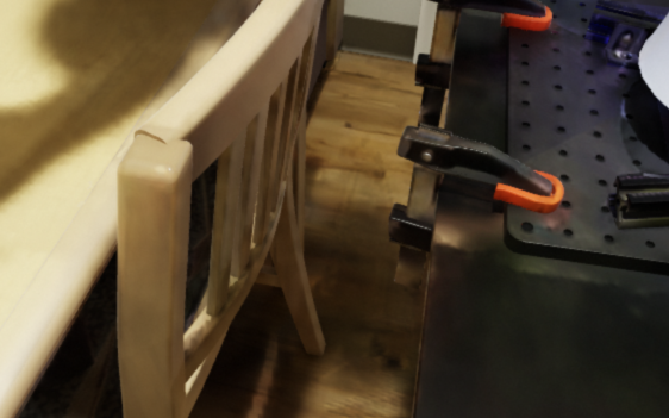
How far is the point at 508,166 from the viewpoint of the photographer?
46.3 cm

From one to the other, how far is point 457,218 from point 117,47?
0.325 meters

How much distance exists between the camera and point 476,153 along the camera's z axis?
0.464 metres

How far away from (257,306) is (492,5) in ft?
2.915

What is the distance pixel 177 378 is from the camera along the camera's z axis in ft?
1.835

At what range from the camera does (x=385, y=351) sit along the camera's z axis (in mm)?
1323

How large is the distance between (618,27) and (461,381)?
33.8 centimetres

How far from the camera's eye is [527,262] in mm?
457

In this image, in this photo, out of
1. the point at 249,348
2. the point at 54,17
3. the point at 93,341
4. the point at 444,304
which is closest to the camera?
the point at 444,304

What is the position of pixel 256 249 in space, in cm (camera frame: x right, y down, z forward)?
(-7.7, 4.0, 71.9)

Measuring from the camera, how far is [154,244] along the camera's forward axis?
0.421 metres

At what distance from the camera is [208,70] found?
424 mm

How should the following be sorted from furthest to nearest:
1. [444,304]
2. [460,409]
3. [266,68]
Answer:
[266,68], [444,304], [460,409]

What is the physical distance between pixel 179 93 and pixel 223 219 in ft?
0.546

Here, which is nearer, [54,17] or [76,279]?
[76,279]

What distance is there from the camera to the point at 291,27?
1.575 feet

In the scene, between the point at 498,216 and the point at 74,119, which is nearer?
the point at 498,216

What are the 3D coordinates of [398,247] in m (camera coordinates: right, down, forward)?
(0.131, 0.078, 1.497)

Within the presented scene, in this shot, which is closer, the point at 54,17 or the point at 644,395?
the point at 644,395

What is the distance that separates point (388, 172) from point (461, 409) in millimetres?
1281

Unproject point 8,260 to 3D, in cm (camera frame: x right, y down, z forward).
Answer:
(-20.1, 3.2, 45.3)

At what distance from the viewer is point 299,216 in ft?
4.057

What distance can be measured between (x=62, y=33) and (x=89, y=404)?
0.352m
